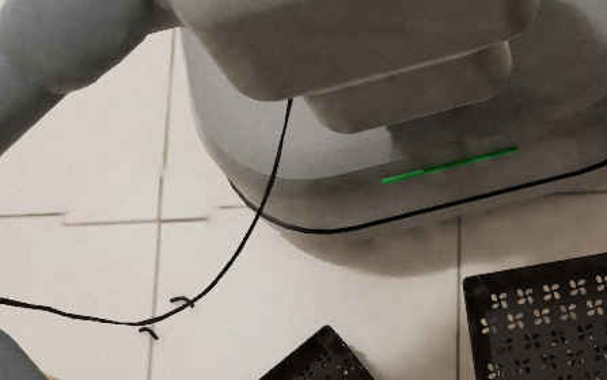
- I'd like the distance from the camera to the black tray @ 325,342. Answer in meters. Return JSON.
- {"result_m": 1.98}
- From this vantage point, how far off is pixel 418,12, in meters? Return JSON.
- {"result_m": 1.36}
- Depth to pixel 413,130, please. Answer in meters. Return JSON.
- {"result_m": 1.82}
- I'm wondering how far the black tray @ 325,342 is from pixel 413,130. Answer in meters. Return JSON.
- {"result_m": 0.32}
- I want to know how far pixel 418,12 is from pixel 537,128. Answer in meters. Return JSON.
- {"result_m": 0.48}
